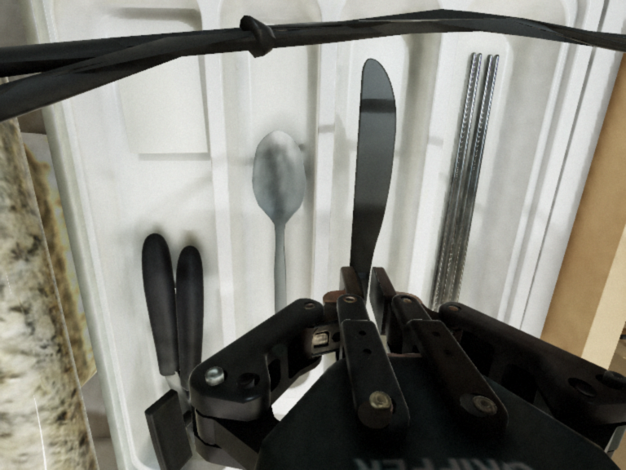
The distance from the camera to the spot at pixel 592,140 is 0.166 m.
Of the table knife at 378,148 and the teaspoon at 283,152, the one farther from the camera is the teaspoon.
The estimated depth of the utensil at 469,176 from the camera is 0.206 m.
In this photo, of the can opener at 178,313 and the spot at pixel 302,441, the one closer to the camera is the spot at pixel 302,441.
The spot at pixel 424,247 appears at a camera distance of 0.191 m.
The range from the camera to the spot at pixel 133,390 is 0.238 m.
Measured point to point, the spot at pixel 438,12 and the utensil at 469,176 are 0.148 m apart.
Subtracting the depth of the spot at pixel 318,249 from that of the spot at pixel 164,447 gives 0.033 m.
